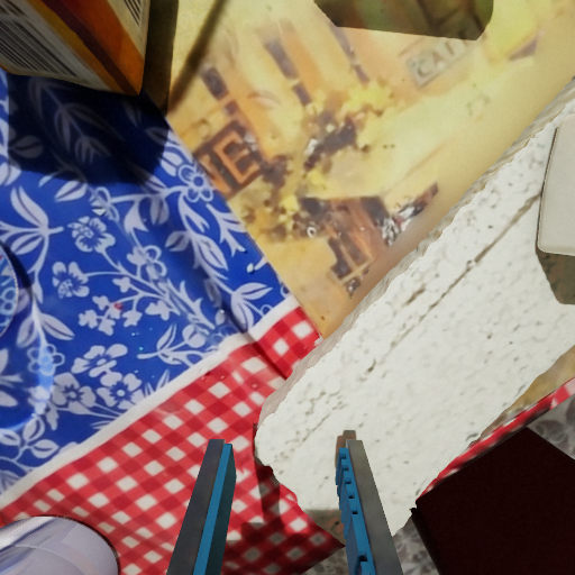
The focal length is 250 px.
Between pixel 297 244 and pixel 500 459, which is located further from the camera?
pixel 500 459

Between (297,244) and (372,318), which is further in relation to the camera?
(297,244)

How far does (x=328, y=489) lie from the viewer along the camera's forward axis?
5.06 inches

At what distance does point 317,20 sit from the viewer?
12.3cm

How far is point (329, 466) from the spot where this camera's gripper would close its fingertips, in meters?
0.043

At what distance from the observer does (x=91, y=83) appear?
11.7 centimetres

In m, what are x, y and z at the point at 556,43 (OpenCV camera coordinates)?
(0.140, -0.127, 0.129)

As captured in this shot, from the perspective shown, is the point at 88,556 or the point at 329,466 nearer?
the point at 329,466

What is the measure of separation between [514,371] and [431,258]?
0.239 ft

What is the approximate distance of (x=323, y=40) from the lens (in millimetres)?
124

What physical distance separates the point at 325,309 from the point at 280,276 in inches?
1.26

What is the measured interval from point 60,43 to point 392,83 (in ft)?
0.478

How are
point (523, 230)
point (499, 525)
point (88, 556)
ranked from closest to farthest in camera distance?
point (523, 230) < point (88, 556) < point (499, 525)

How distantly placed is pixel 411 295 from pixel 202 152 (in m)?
0.127

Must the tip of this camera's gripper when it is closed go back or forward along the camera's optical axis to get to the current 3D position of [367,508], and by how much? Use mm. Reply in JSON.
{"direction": "back", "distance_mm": 23}

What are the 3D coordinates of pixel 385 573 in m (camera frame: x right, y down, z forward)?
(0.025, 0.072, 0.062)

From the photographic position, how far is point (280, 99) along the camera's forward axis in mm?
127

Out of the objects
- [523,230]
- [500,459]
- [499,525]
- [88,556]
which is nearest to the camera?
[523,230]

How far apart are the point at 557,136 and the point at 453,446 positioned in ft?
0.496

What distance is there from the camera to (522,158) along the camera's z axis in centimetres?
11.0

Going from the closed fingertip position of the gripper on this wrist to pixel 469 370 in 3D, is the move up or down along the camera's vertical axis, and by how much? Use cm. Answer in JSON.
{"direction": "up", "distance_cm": 2.8}

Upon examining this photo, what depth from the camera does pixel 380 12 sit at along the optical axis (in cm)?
12.4

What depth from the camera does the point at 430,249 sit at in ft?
0.372

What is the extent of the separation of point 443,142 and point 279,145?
0.088 meters

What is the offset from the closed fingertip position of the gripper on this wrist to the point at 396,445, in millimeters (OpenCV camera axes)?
(57, 12, 28)

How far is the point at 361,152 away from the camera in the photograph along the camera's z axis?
132 millimetres

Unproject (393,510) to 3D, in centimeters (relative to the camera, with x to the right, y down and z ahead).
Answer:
(5.6, 11.9, 13.2)
